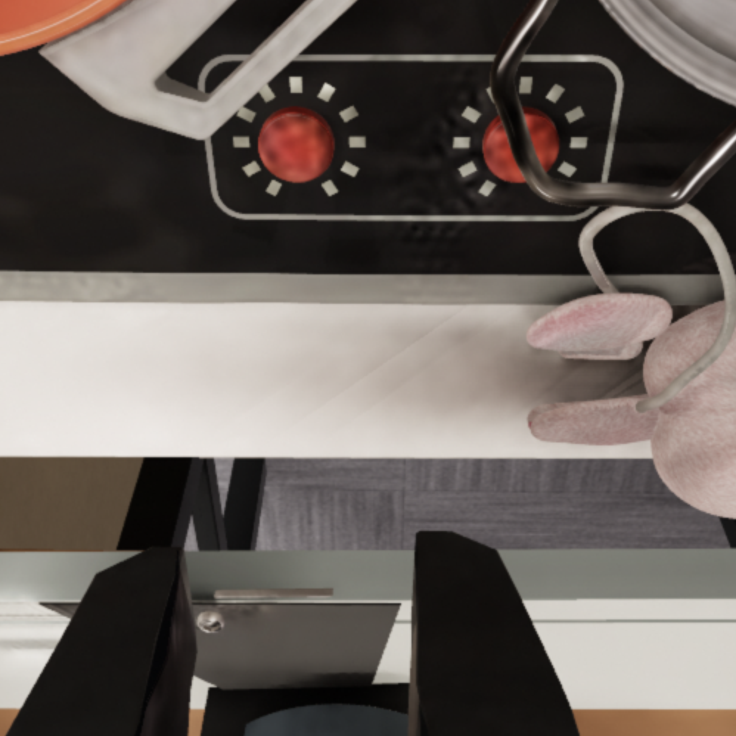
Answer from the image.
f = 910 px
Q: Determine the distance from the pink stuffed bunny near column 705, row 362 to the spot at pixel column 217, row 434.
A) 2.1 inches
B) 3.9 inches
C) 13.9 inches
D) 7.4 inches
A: B
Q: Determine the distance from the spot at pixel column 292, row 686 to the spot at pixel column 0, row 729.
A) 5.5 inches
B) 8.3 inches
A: A
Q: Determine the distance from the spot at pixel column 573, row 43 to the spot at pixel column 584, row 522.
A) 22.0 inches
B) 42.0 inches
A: B
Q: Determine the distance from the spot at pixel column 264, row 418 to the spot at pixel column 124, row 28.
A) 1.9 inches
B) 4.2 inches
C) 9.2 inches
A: B
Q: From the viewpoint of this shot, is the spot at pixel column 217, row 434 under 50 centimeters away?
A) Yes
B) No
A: A
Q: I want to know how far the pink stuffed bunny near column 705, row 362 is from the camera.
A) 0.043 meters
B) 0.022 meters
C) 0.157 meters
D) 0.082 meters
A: C
